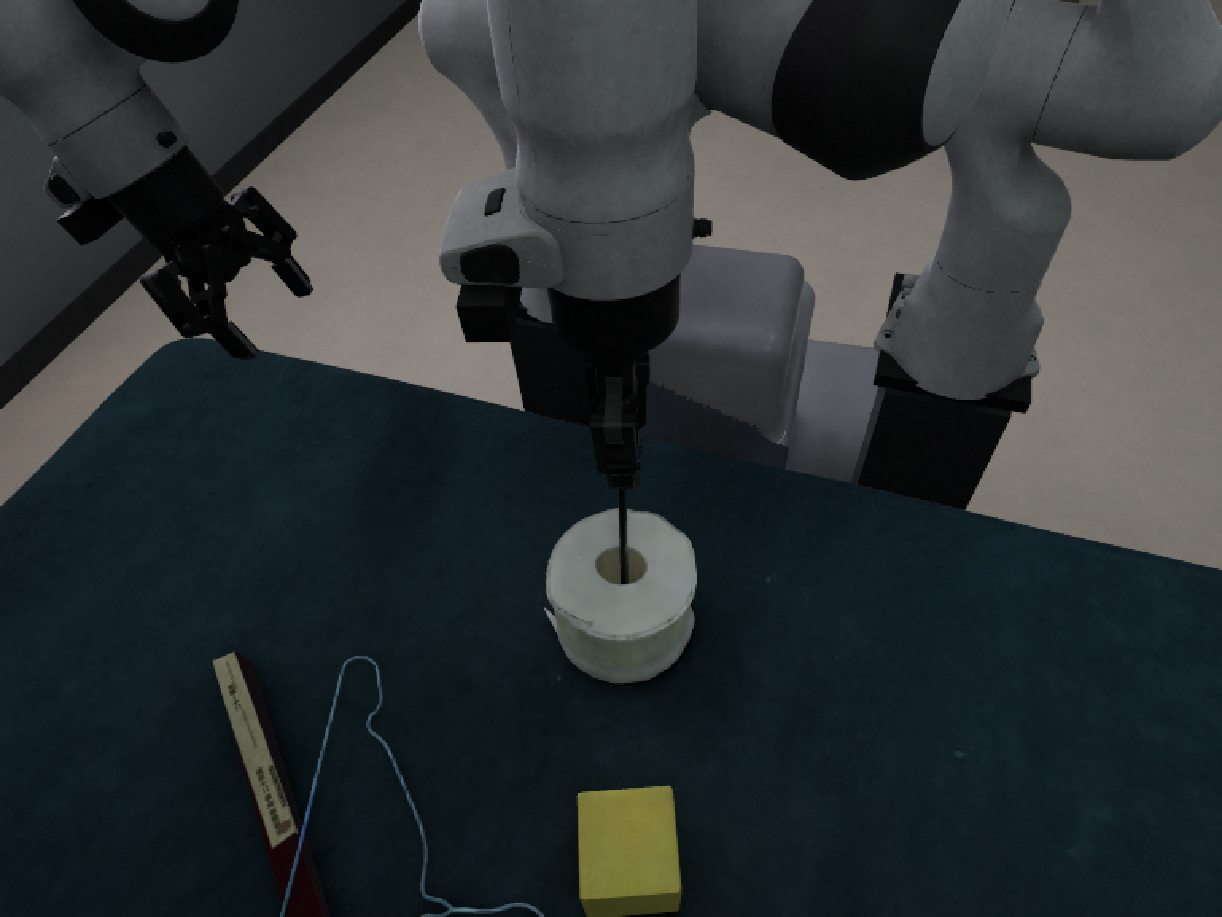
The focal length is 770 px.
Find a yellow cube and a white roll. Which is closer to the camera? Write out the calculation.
Yellow cube: at (614, 852), depth: about 54.7 cm
White roll: at (656, 593), depth: about 64.5 cm
Compare the depths: 54.7 < 64.5
Closer to the camera: yellow cube
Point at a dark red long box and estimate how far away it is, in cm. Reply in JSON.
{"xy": [231, 678], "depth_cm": 69.6}
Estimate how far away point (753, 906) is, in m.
0.583
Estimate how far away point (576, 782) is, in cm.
64.9
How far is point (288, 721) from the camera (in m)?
0.699
